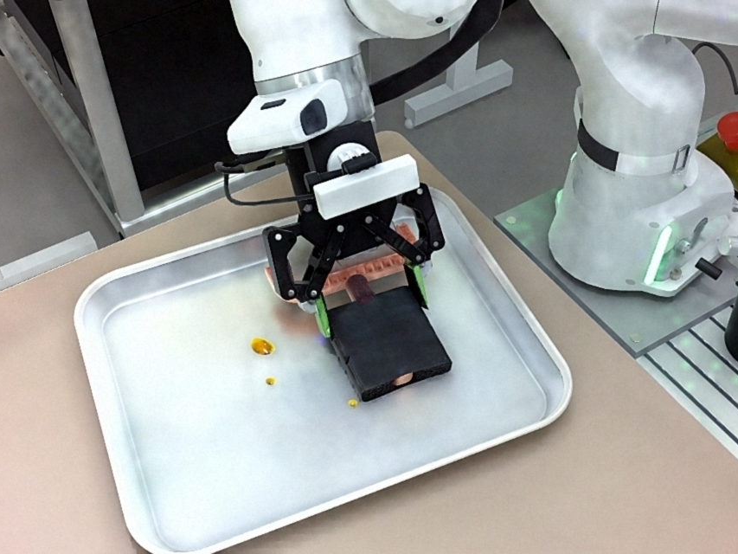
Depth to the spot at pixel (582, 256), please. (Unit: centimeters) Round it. 103
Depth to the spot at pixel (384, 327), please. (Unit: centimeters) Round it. 82
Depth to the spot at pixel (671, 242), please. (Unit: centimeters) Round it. 101
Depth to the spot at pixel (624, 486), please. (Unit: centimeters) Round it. 74
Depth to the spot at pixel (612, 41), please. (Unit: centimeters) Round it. 85
